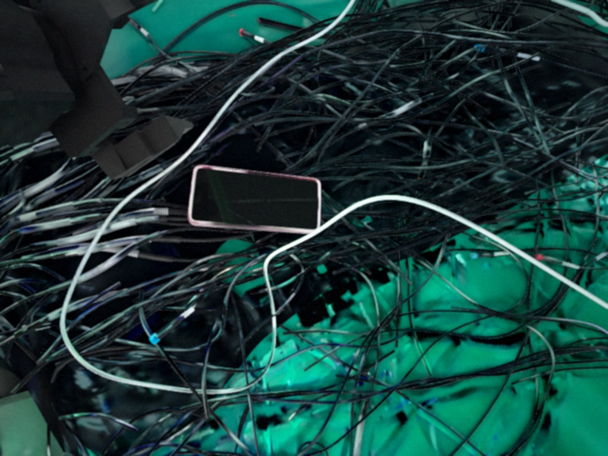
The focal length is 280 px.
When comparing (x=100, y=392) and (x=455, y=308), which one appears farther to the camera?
(x=455, y=308)

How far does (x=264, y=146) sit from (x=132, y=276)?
0.780ft

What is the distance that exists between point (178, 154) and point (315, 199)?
0.195 metres

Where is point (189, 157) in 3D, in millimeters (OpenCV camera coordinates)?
(-151, -93, 367)

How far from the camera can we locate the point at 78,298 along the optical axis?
0.329m

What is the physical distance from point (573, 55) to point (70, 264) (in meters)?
0.862

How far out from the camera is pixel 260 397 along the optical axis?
14.45 inches

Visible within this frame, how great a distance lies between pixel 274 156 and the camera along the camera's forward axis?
0.398m

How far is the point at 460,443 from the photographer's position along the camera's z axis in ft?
1.276

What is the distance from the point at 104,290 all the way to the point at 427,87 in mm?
518

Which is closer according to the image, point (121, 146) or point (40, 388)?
point (121, 146)

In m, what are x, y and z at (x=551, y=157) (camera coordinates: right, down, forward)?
(0.422, -0.121, 0.475)

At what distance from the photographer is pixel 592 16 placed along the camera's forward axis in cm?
27.2

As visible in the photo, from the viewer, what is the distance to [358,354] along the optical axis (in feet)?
1.260

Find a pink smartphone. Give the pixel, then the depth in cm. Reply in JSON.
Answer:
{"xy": [271, 198], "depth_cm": 36.0}

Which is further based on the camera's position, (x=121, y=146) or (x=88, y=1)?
(x=121, y=146)

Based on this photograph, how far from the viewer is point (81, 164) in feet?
1.133

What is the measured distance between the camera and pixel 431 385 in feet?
1.324
